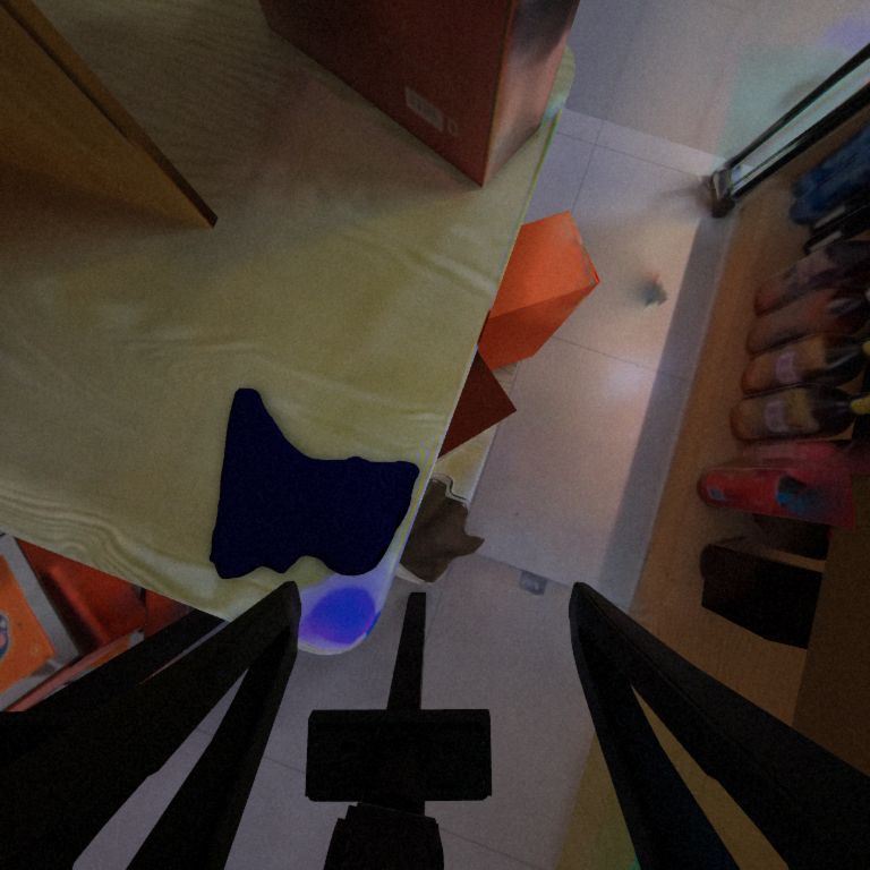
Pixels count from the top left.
| pixel column 446, row 743 forward offset from fingertips along the gripper's axis (centimeters) | 11 |
| gap fingertips the dark blue cloth at column 263, row 469 (centimeters) | 24 |
| finger-to-pixel column 301, row 517 gap (centimeters) | 21 |
| TCP correction for pixel column 446, row 743 (centimeters; use signs: + is right and up) | (1, -36) |
| fingertip distance (pixel column 445, row 95) (centimeters) | 39 |
